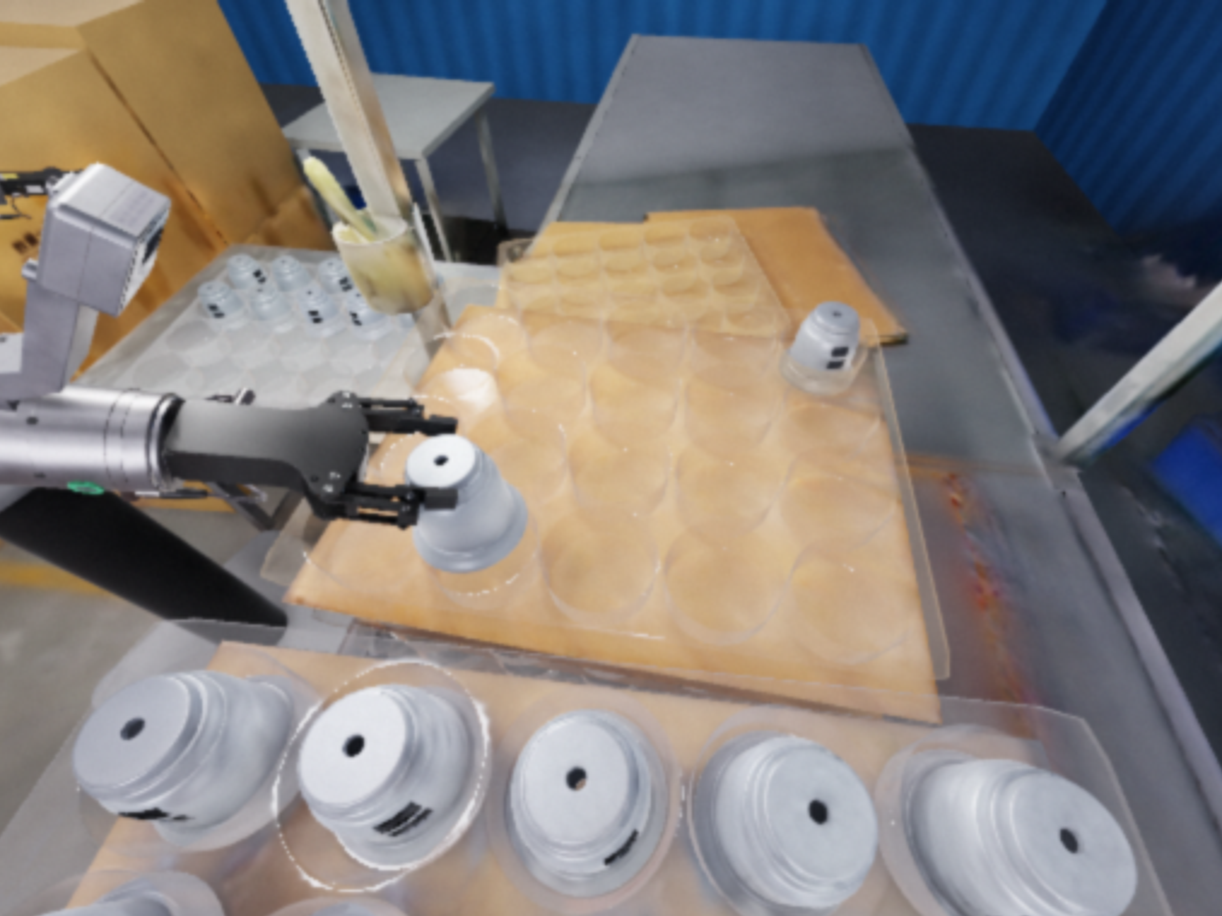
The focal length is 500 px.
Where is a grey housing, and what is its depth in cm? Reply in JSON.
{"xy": [497, 519], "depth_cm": 37.5}
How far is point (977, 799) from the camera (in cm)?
23.8
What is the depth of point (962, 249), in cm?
126.1
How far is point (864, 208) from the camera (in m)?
1.397
